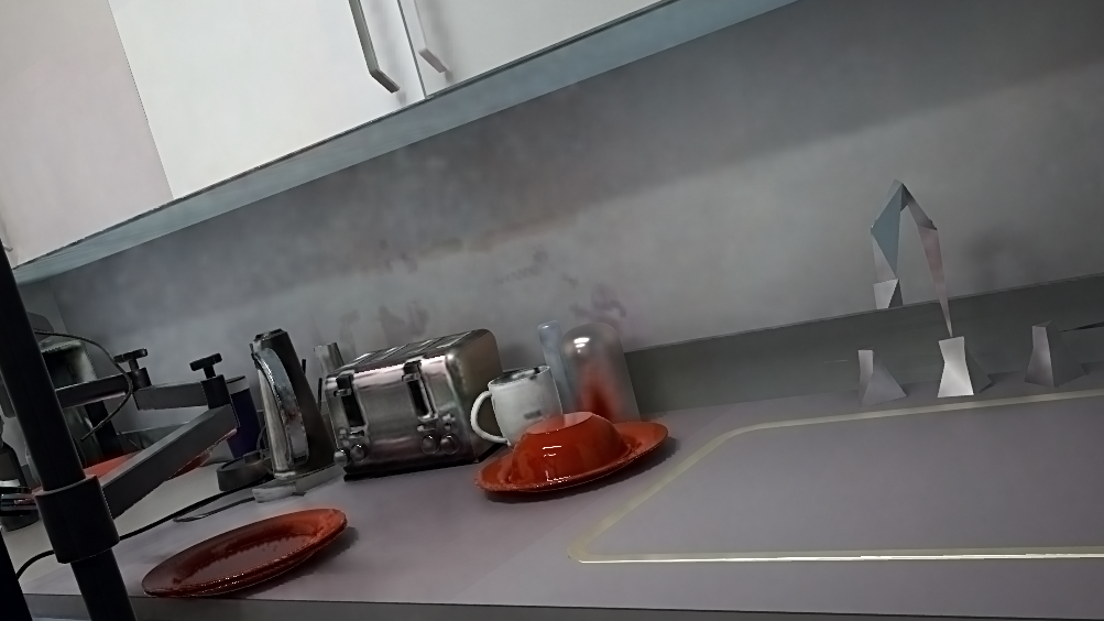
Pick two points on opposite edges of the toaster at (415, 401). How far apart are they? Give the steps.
Physical size ≈ 21.5 cm
Opposite edges: (407, 343), (426, 471)
Size in pixels = √((426 − 407)² + (471 − 343)²) = 129 px
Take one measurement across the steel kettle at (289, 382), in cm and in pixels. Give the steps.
Physical size ≈ 24.5 cm
Opposite edges: (279, 328), (306, 474)
Size in pixels = √((306 − 279)² + (474 − 328)²) = 148 px
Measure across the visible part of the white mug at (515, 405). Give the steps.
Physical size ≈ 13.7 cm
Opposite edges: (477, 433), (553, 378)
Size in pixels = √((553 − 477)² + (433 − 378)²) = 94 px
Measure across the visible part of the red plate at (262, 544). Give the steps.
Physical size ≈ 25.7 cm
Opposite edges: (141, 585), (345, 517)
Size in pixels = √((345 − 141)² + (585 − 517)²) = 215 px
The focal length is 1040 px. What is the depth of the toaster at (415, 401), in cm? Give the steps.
Distance from the camera = focal length × physical size / size in pixels = 1040 × 21.5 / 129 = 173.3 cm
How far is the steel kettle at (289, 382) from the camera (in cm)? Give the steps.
Distance from the camera = focal length × physical size / size in pixels = 1040 × 24.5 / 148 = 172.2 cm
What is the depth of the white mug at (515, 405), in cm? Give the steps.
Distance from the camera = focal length × physical size / size in pixels = 1040 × 13.7 / 94 = 151.6 cm
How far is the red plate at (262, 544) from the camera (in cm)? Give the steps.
Distance from the camera = focal length × physical size / size in pixels = 1040 × 25.7 / 215 = 124.3 cm
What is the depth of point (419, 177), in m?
1.729
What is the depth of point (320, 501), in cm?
160.1
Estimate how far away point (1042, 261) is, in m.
1.219
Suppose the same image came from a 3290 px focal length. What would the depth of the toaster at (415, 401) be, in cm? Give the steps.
Distance from the camera = focal length × physical size / size in pixels = 3290 × 21.5 / 129 = 548.3 cm
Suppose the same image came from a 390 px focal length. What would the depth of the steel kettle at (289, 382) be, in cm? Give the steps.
Distance from the camera = focal length × physical size / size in pixels = 390 × 24.5 / 148 = 64.6 cm
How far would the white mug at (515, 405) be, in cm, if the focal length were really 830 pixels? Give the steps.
Distance from the camera = focal length × physical size / size in pixels = 830 × 13.7 / 94 = 121.0 cm
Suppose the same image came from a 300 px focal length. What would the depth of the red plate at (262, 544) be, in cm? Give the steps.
Distance from the camera = focal length × physical size / size in pixels = 300 × 25.7 / 215 = 35.9 cm
